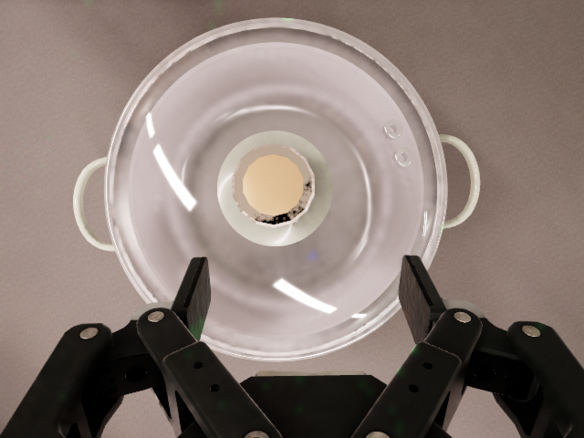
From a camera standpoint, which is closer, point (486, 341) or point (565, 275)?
point (486, 341)

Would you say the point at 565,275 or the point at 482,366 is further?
the point at 565,275

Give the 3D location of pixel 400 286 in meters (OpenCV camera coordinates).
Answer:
(0.045, 0.028, 0.177)

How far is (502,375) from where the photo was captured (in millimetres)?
127

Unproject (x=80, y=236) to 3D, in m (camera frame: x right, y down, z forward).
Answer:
(-0.216, 0.018, 0.438)

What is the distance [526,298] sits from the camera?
44.2 cm

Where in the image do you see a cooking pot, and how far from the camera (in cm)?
[77,192], 32.2 cm

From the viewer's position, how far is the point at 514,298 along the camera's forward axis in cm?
44.1

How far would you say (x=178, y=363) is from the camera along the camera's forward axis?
0.355ft

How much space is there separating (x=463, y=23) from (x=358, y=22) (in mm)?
108

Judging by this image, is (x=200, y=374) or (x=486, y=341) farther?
(x=486, y=341)

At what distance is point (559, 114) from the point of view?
0.440 meters

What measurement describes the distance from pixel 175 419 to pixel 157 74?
239mm

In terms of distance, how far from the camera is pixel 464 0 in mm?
438

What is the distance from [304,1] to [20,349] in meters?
0.460

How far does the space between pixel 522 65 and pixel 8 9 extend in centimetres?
52.7

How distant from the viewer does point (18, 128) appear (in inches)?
17.17

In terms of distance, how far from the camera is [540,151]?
0.440 metres
